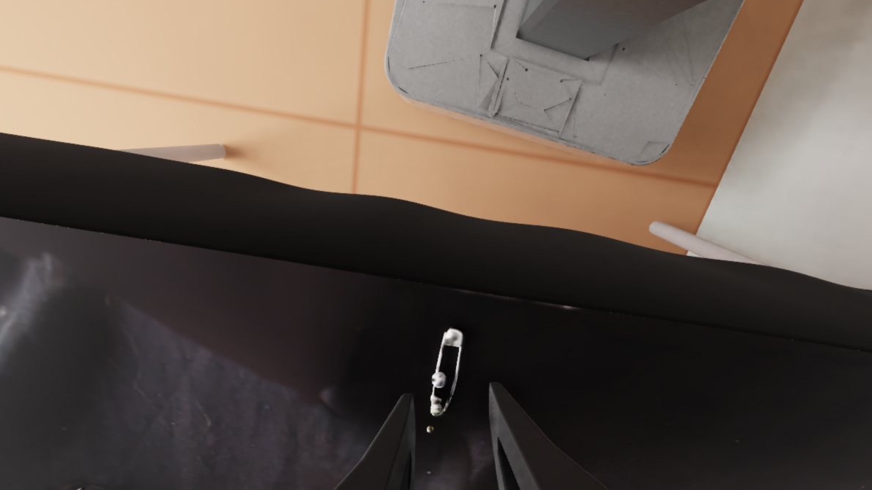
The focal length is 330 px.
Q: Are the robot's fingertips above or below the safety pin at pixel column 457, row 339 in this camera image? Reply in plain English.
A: The robot's fingertips appear below the safety pin at pixel column 457, row 339 in the camera image.
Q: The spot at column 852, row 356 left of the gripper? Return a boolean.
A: false
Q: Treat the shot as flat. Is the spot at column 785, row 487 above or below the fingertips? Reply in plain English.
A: The spot at column 785, row 487 appears below the fingertips in the shot.
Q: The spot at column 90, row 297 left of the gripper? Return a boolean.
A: true
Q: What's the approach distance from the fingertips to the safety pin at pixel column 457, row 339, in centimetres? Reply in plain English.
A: The remaining forward travel before the fingers are even with the safety pin at pixel column 457, row 339 is 1.0 cm.
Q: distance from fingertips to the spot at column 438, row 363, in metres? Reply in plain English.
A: The gap between the jaw tips and the spot at column 438, row 363 is about 0.013 m.
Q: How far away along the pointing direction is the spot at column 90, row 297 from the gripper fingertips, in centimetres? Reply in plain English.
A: Ignoring sideways offset, the spot at column 90, row 297 is ahead of the fingertips along the tool axis by 1.2 cm.
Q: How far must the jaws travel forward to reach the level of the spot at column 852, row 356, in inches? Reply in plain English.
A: Along the gripper's pointing direction, the spot at column 852, row 356 lies ahead of the fingertips by 0.5 in.
